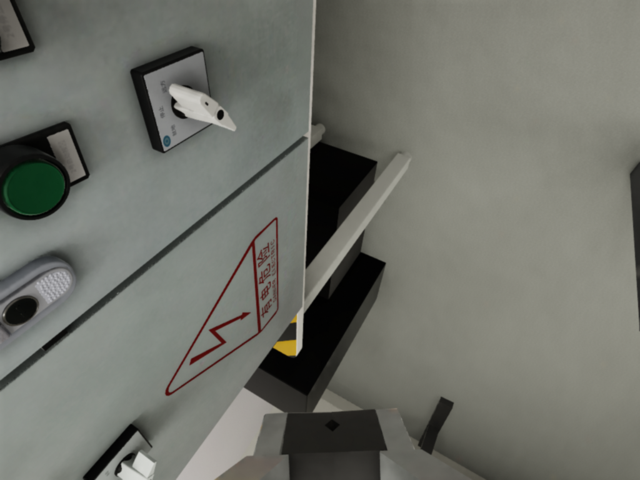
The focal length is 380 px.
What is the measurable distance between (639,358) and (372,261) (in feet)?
3.19

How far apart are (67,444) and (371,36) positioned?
114.0 centimetres

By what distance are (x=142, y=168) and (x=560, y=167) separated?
3.713 feet

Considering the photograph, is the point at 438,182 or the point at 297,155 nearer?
the point at 297,155

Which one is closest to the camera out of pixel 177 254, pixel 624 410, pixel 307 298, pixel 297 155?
pixel 177 254

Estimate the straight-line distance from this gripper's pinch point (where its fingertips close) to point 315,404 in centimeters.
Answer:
143.5

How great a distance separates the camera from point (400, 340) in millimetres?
1906

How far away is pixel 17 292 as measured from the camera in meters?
0.19

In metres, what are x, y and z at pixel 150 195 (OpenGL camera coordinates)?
(-0.111, 0.029, -0.250)

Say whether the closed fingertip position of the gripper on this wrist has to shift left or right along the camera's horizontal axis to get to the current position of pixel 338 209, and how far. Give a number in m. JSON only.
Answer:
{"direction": "right", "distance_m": 0.053}

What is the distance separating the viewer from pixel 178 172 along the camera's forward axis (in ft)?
0.87

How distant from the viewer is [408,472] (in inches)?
2.39

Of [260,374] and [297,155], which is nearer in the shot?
[297,155]

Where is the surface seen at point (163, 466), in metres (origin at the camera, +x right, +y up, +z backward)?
(-0.172, -0.248, -0.417)

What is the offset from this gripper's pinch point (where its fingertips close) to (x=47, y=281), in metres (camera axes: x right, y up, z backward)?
(-0.144, 0.024, -0.110)

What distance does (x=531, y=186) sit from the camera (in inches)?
44.06

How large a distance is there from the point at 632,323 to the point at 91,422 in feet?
4.96

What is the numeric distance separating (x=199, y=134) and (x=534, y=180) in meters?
1.10

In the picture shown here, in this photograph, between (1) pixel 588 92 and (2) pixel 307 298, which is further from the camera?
(1) pixel 588 92

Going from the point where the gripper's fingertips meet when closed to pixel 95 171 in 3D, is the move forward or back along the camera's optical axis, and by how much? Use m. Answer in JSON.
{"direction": "forward", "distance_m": 0.121}

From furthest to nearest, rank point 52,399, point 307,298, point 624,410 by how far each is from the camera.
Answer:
point 624,410 > point 307,298 > point 52,399

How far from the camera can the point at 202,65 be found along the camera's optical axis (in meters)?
0.23

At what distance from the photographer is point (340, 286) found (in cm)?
151.3

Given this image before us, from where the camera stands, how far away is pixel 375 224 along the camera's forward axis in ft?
4.97

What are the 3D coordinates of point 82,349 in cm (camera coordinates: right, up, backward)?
(-15.5, -7.2, -24.8)

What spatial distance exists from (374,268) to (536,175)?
70.4 cm

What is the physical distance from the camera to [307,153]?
0.43 meters
